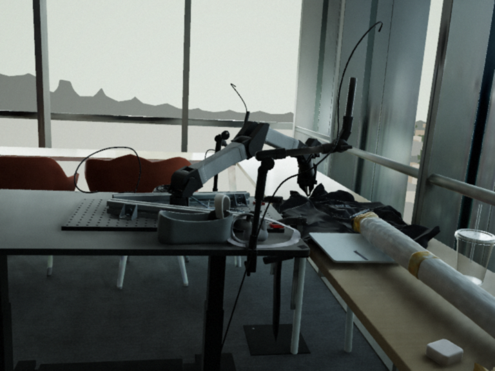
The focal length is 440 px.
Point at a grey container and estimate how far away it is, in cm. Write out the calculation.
Position in the image: (221, 222)
Endpoints: (157, 217), (232, 220)
Apparent size = √((232 − 157)² + (220 − 217)²) = 75 px
True size ≈ 18.8 cm
Distance = focal length × true size ÷ apparent size = 440 × 18.8 ÷ 75 = 110.3 cm
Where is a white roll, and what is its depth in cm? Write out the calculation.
Position in the image: (397, 241)
Endpoints: (421, 281), (439, 258)
Apparent size = √((439 − 421)² + (281 − 258)²) = 29 px
True size ≈ 7.0 cm
Distance = focal length × true size ÷ apparent size = 440 × 7.0 ÷ 29 = 106.2 cm
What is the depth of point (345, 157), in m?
2.691
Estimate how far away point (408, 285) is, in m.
1.078
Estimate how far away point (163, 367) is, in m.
1.527
